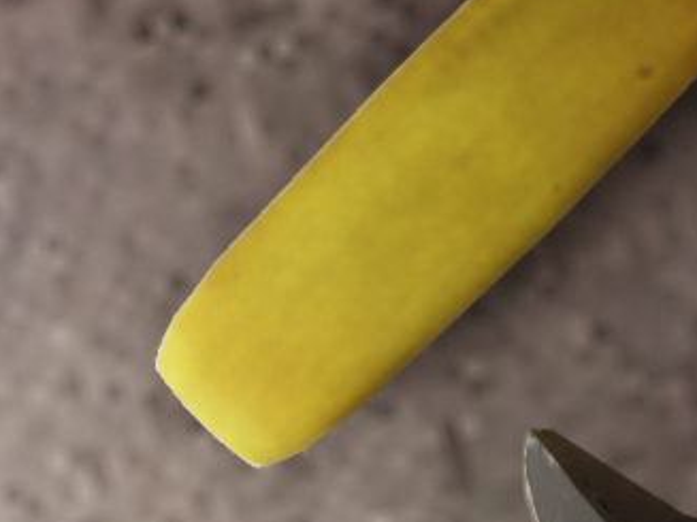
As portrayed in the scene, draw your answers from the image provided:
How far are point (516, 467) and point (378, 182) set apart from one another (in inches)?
2.42

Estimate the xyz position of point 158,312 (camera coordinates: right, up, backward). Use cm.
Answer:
(-3.2, -0.9, -20.9)

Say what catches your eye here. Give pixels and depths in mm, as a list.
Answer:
- yellow handled chisel (305, 348): 176 mm

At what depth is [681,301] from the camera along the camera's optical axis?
0.210 meters

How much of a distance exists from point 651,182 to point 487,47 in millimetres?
48

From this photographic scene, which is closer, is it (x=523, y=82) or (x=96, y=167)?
(x=523, y=82)

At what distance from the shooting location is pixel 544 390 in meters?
0.210

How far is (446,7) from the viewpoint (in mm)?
209

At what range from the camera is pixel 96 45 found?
208 millimetres

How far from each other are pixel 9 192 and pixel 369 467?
0.076 meters

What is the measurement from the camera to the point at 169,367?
0.181m

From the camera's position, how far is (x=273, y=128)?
209 millimetres

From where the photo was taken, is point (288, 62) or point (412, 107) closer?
point (412, 107)

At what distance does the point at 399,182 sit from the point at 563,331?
50 millimetres

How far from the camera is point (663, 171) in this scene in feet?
0.689

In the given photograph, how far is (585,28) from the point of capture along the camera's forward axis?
17.6 centimetres

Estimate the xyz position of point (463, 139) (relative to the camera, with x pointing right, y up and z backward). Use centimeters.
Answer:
(1.6, 1.7, -17.5)
